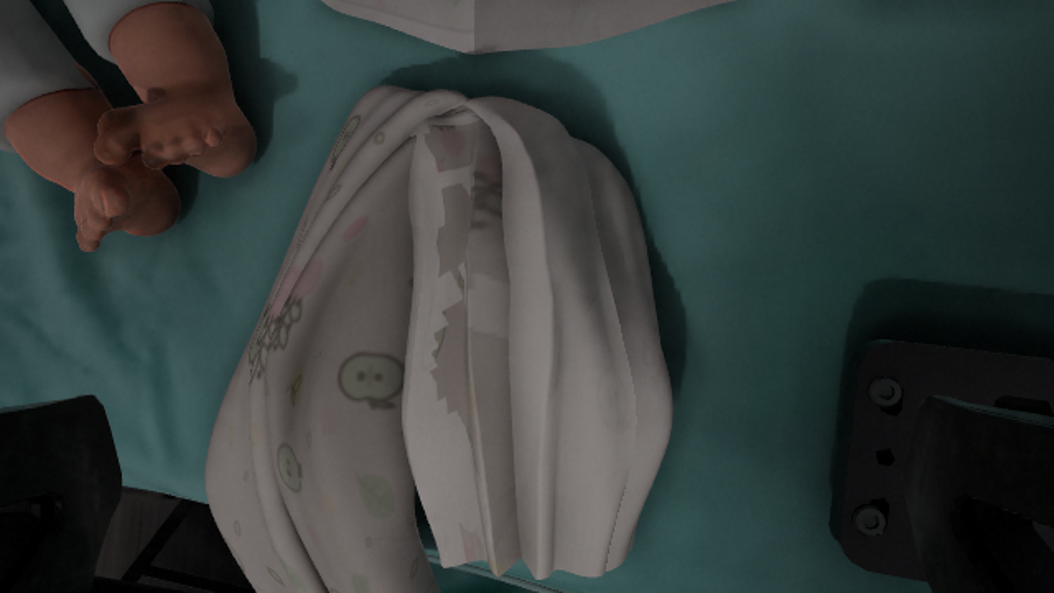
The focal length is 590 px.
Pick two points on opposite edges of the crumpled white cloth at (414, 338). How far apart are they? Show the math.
True size ≈ 13.6 cm
Edge pixels: (250, 338), (660, 338)
Size in pixels = 660 − 250 = 410 px
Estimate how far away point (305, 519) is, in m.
0.210
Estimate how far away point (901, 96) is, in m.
0.201
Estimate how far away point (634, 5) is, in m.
0.216
